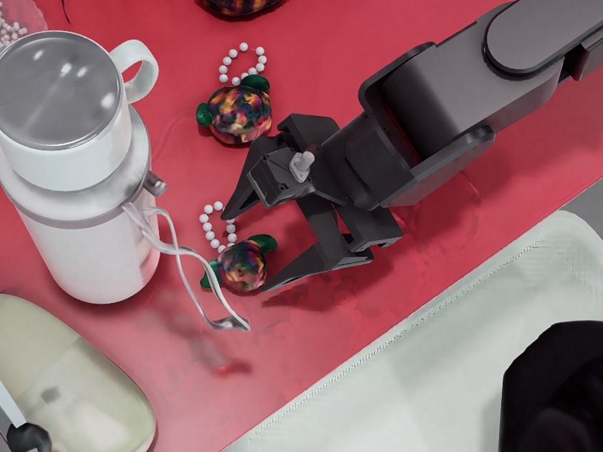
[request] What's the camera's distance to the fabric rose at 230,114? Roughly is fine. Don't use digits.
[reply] seventy-two centimetres
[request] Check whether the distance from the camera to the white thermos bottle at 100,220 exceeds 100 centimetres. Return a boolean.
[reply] false
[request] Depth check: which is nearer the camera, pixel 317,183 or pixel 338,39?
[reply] pixel 317,183
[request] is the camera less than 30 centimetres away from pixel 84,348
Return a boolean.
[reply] false
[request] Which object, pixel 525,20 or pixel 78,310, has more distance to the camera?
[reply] pixel 78,310
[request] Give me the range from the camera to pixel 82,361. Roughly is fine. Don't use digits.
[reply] sixty-five centimetres
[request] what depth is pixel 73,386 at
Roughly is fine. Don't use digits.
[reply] sixty-four centimetres
